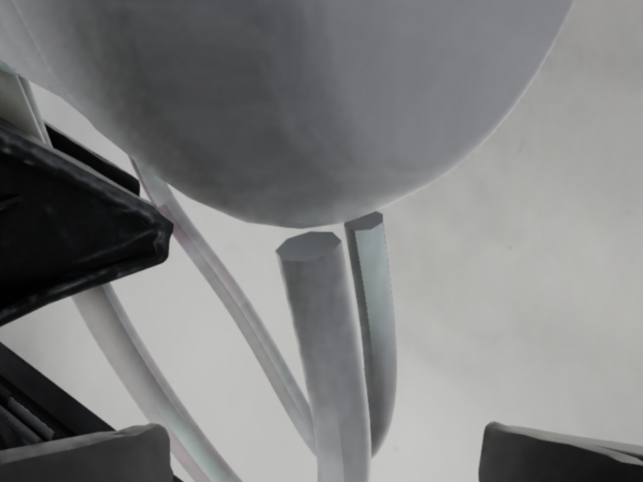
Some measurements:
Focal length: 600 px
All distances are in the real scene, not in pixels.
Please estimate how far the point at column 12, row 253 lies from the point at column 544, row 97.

About 252 mm apart.

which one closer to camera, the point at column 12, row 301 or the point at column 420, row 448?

The point at column 12, row 301, by the look of it.

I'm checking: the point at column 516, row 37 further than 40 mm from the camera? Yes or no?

yes

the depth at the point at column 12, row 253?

That's 124 mm.

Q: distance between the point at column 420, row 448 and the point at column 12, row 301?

My estimate is 254 mm.

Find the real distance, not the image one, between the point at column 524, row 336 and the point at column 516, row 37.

Close to 247 mm.

